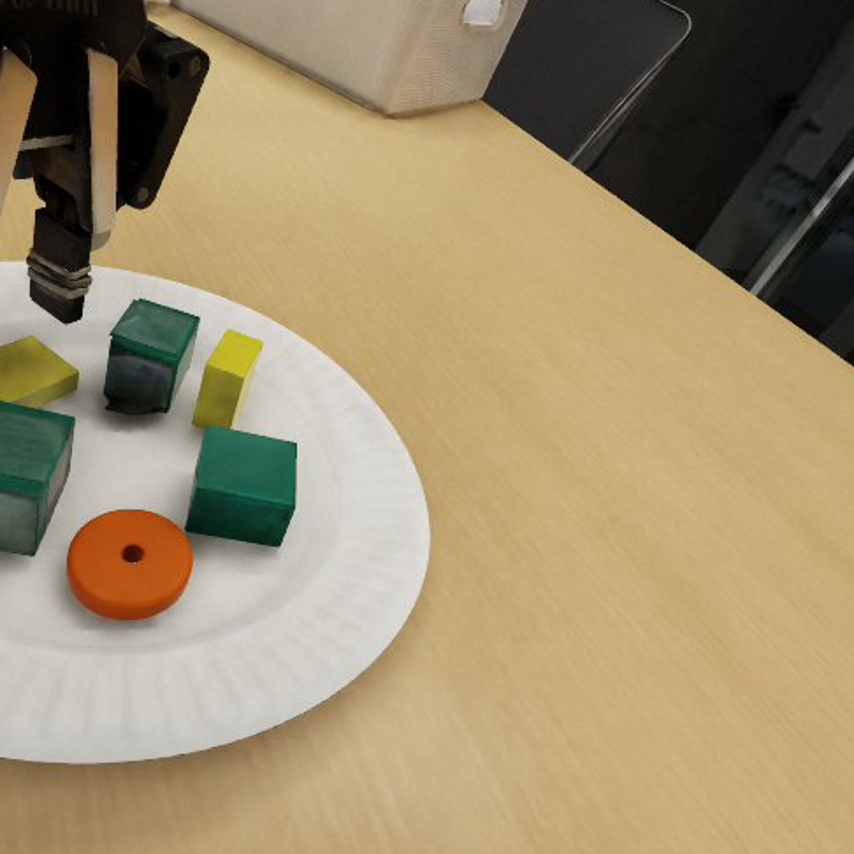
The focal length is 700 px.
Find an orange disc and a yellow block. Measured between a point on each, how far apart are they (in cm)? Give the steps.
Orange disc: at (155, 580), depth ~ 21.3 cm
Yellow block: at (229, 361), depth ~ 26.8 cm
Difference in the image plane ~ 7.0 cm
Depth difference = 26.8 - 21.3 = 5.5 cm
Total distance = sqrt(difference in the image plane**2 + depth difference**2) = sqrt(7.0**2 + 5.5**2) = 8.9 cm
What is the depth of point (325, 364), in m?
0.33
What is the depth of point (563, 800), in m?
0.21
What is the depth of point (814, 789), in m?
0.24
